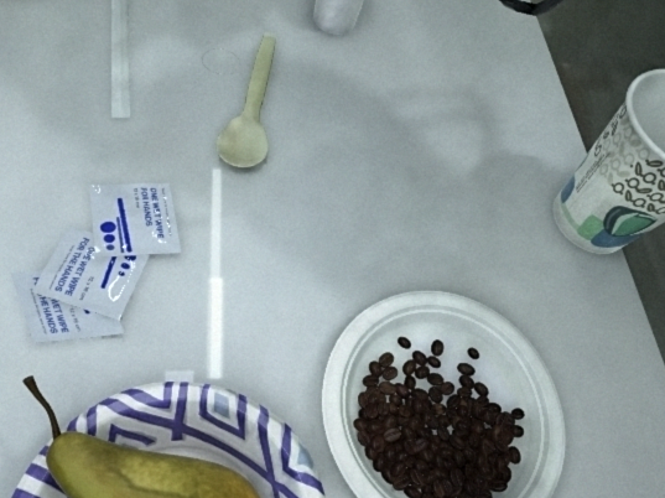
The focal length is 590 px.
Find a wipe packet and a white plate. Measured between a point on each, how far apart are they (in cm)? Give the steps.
Wipe packet: at (104, 280), depth ≈ 36.3 cm
White plate: at (453, 315), depth ≈ 38.4 cm
Offset in the image plane ≈ 22.2 cm
Depth offset = 38.4 - 36.3 = 2.1 cm
Distance = √(offset in the image plane² + depth offset²) = √(22.2² + 2.1²) = 22.3 cm
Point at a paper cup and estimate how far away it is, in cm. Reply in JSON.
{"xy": [624, 170], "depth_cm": 37.0}
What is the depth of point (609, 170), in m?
0.381
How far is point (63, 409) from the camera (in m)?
0.327
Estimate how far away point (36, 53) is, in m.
0.448
